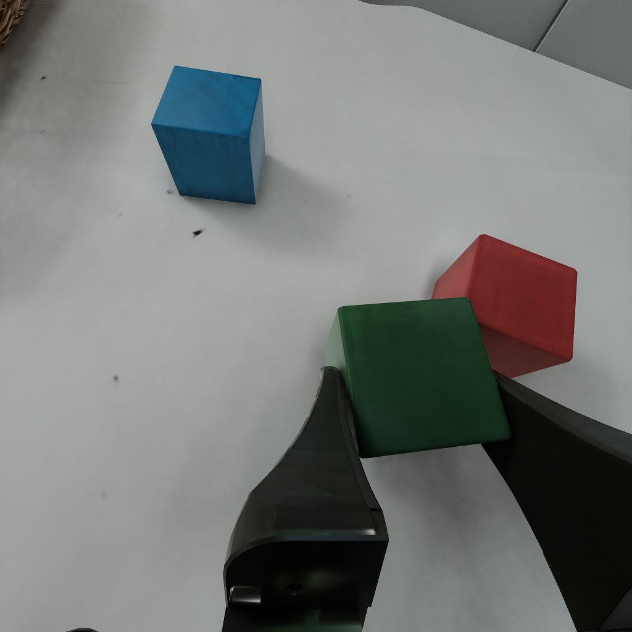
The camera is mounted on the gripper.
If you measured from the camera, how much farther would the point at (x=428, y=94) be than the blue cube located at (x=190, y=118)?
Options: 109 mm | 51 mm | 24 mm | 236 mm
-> 109 mm
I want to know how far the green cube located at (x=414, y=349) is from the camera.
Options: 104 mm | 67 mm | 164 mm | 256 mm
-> 104 mm
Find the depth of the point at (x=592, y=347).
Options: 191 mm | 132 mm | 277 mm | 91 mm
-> 191 mm
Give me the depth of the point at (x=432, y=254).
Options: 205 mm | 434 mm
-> 205 mm
